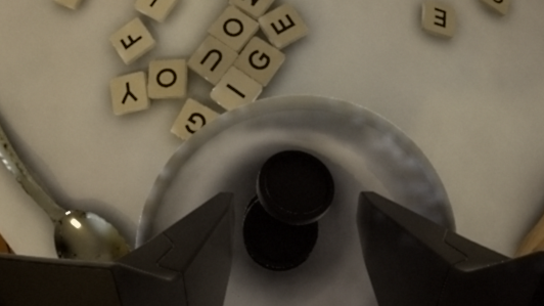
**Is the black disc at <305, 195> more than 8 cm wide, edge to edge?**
No

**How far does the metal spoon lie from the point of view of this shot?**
Around 18.7 cm

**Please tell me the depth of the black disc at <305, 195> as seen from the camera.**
Around 15.6 cm

